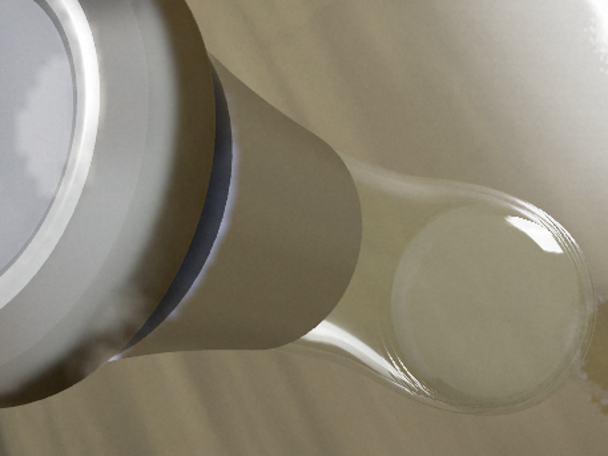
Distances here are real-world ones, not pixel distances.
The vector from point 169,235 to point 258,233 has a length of 0.030 metres.
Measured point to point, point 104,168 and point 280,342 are 0.074 metres apart.
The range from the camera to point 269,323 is 0.174 metres.
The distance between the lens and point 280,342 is 0.187 metres.
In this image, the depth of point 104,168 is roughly 0.119 metres.
